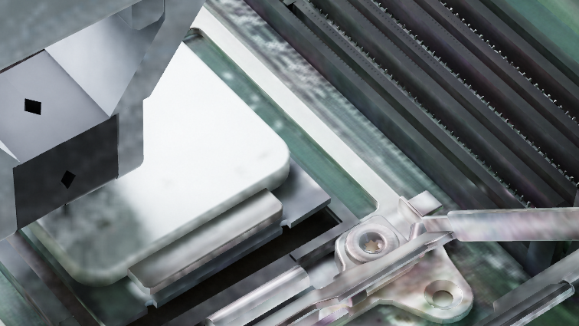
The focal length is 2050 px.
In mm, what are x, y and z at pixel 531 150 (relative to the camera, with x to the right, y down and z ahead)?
(41, -2, 350)

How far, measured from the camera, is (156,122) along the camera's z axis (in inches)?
13.49

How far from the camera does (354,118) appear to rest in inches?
14.20

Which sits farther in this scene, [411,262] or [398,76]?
[398,76]

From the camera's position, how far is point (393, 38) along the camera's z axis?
14.52 inches

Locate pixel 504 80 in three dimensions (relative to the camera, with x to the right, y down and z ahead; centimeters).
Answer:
(3.8, -1.5, 36.4)

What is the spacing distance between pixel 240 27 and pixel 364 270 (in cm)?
7.1

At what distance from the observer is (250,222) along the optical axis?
333mm

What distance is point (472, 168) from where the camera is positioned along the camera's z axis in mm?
348

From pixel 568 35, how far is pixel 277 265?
8.0 cm

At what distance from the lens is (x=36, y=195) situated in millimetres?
313

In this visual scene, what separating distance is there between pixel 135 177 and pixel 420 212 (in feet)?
0.155

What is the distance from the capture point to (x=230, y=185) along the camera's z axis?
33.5 cm

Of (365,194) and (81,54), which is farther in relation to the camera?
(365,194)

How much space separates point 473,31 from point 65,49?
0.091 metres

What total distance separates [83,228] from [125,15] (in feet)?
0.143

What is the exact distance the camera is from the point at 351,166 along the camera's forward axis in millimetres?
351

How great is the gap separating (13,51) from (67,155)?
0.040m

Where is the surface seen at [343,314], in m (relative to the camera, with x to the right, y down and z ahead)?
(0.009, 0.024, 0.328)

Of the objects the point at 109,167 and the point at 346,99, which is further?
the point at 346,99

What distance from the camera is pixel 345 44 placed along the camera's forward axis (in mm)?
366
